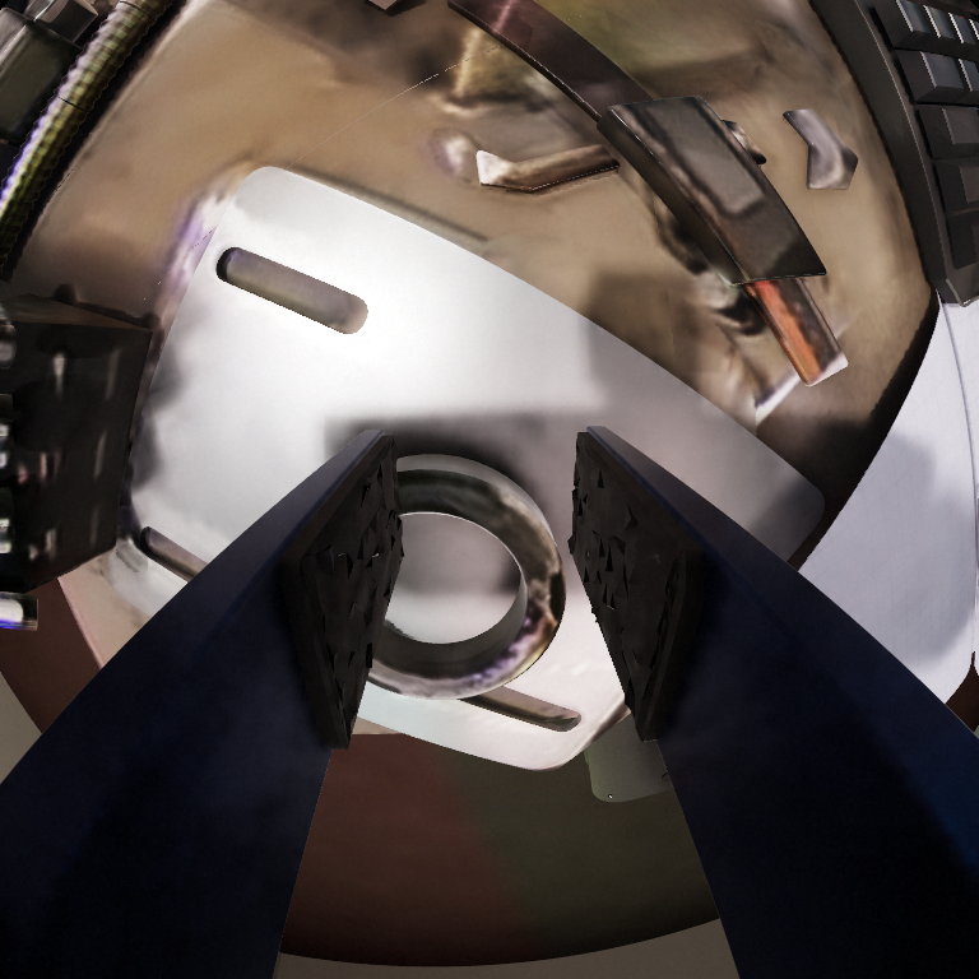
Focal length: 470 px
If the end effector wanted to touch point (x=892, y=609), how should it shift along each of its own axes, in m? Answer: In the end effector's own frame, reaching point (x=892, y=609) takes a move of 0.15 m right, 0.05 m down and 0.01 m forward.
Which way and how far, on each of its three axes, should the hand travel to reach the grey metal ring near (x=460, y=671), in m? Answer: 0.01 m left, 0.06 m down and 0.01 m forward, relative to the hand.
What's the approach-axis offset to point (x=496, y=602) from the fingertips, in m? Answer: Approximately 0.03 m.
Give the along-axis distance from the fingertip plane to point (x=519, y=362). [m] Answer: 0.03 m.
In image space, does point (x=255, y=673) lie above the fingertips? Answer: No.
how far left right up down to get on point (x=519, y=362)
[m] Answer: 0.01 m right and 0.02 m up, roughly.
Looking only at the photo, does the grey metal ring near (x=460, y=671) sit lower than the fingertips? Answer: Yes.
